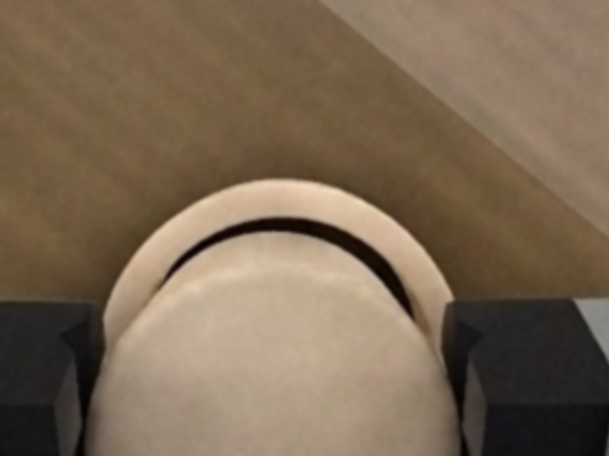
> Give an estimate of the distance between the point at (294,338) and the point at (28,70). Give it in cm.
5.9 centimeters
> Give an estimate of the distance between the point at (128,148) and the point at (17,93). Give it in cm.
1.5 centimeters
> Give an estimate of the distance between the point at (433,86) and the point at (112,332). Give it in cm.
4.7 centimeters
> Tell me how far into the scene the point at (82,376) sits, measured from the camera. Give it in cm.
7.5 centimeters
